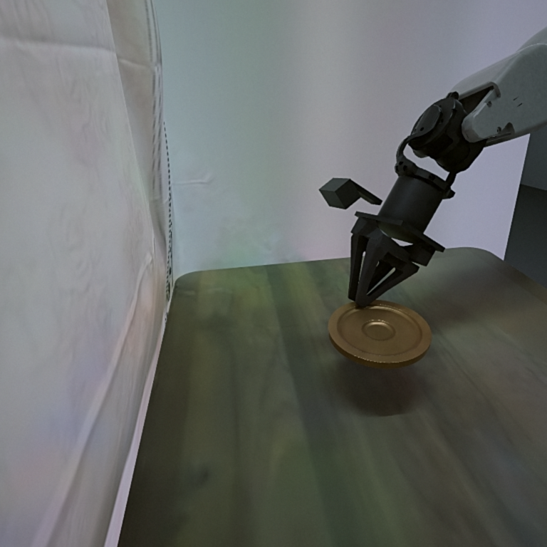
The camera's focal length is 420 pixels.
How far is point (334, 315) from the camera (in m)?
0.48
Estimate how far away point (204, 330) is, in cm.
61.1
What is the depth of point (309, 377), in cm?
50.8
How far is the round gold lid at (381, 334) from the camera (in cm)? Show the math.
True size ≈ 11.0 cm
Edge pixels: (328, 334), (431, 334)
Apparent size = 431 − 328 = 103 px
Depth = focal length × true size ÷ apparent size = 420 × 11.0 ÷ 103 = 44.9 cm
